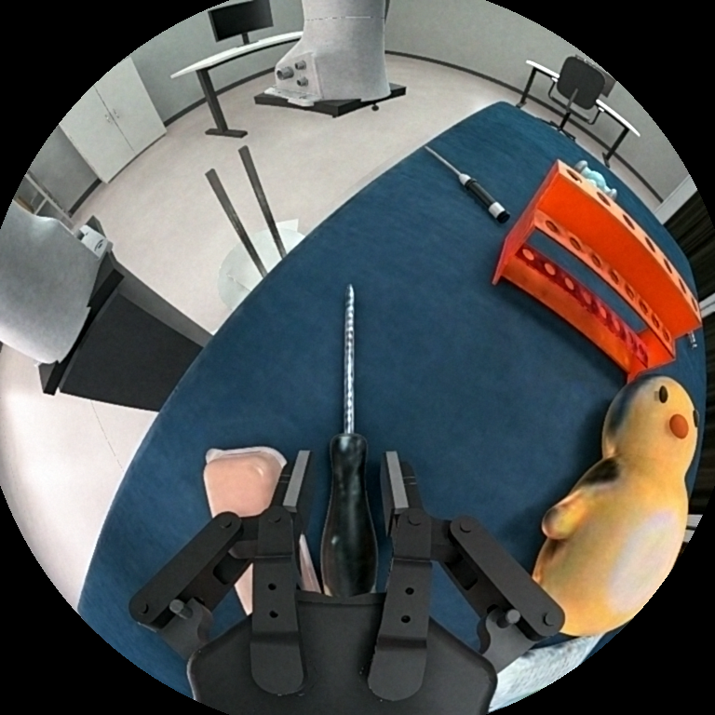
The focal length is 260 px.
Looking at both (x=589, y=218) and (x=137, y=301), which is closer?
(x=589, y=218)

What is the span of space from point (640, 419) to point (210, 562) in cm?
22.7

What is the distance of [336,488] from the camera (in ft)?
0.393

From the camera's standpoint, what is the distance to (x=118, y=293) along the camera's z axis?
17.9 cm

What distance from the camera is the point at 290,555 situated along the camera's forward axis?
0.212 ft

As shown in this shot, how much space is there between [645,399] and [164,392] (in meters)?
0.539

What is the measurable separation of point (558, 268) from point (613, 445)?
13.3 centimetres

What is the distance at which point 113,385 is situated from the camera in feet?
0.745

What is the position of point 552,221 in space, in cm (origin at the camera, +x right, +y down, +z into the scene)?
(12.7, -8.9, 12.0)

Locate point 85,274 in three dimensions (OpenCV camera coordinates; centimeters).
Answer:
(-27.4, -8.4, 15.0)

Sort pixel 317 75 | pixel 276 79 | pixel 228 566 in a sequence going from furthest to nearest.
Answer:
pixel 276 79 → pixel 317 75 → pixel 228 566

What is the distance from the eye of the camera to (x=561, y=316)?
164 mm

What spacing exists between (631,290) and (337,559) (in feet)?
0.831

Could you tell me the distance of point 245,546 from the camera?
73mm

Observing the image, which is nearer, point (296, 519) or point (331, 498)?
point (296, 519)

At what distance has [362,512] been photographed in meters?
0.114

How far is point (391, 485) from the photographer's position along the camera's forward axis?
3.87 inches
